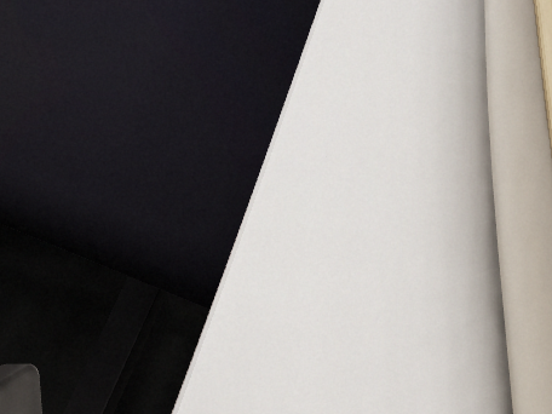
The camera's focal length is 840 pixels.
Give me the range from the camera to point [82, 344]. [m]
Roughly 0.937m from the viewpoint.
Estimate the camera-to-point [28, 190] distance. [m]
0.419m, roughly.
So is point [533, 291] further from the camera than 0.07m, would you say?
yes
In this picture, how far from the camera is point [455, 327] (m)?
Close to 0.138m.
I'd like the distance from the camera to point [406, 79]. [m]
Approximately 0.163m.
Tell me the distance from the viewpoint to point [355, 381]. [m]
0.135m from the camera.
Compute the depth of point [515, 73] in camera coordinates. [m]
Point [515, 73] sits about 0.123m away.
